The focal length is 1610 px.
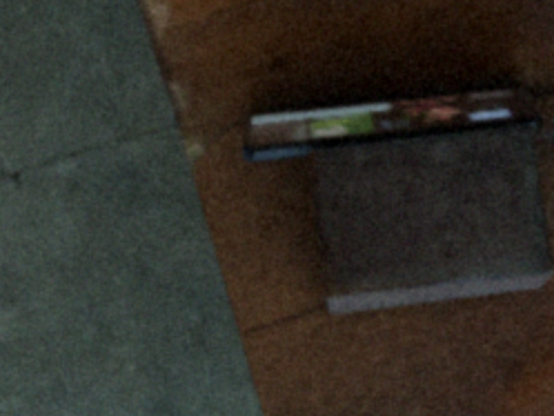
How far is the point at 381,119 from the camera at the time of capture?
0.936m

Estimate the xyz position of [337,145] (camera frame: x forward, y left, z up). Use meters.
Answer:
(0.908, -0.034, 0.035)

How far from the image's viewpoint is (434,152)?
893 mm

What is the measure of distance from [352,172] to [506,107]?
0.344ft

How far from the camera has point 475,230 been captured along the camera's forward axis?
883 millimetres

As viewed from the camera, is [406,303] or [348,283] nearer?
[348,283]

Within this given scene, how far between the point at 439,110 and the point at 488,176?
69mm

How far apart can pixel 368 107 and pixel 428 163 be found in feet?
0.283

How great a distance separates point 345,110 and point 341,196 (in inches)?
3.60

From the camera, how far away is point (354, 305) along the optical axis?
0.930 metres

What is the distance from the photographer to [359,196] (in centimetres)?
89.0

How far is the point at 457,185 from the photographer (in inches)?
34.99

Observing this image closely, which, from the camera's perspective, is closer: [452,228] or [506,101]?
[452,228]

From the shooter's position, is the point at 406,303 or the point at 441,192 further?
the point at 406,303

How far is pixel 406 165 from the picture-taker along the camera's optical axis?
0.892 m

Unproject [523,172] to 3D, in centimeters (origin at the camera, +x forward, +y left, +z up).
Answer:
(88.8, -13.7, 2.0)

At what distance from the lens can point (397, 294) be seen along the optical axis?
0.901m
